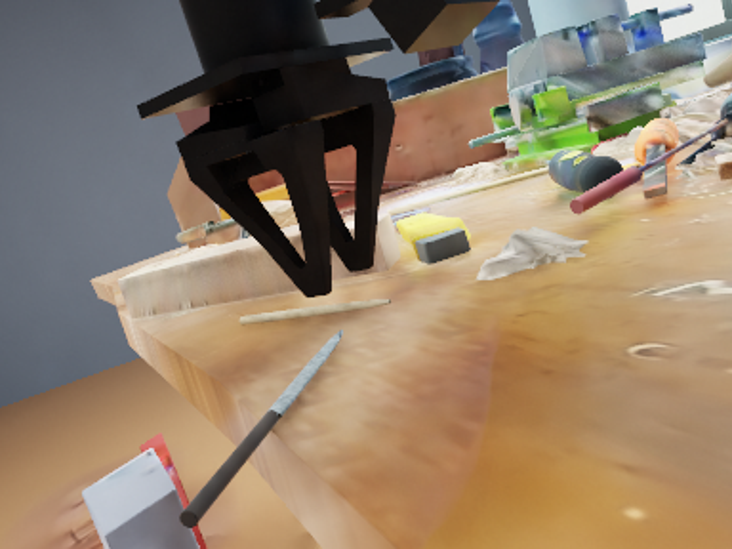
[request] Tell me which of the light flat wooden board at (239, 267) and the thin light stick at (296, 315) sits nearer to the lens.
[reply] the thin light stick
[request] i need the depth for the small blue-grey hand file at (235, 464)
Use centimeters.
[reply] around 18.4 centimetres
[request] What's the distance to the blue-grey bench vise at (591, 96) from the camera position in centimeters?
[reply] around 70.2 centimetres
